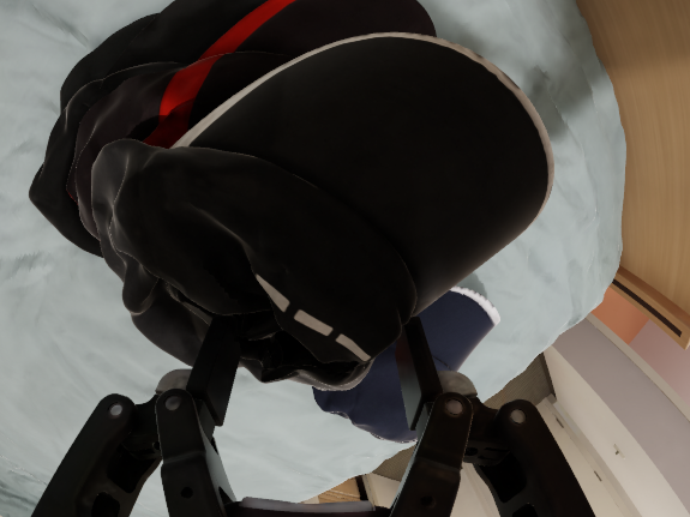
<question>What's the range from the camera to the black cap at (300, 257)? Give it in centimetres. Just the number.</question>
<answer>8.3</answer>
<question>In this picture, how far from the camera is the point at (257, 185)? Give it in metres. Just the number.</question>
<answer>0.079</answer>
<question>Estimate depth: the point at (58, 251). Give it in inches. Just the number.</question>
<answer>9.2</answer>
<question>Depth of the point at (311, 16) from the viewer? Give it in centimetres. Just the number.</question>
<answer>14.5</answer>
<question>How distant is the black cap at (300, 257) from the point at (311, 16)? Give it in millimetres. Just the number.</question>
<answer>153</answer>
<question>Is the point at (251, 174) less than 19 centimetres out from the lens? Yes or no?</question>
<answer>Yes</answer>
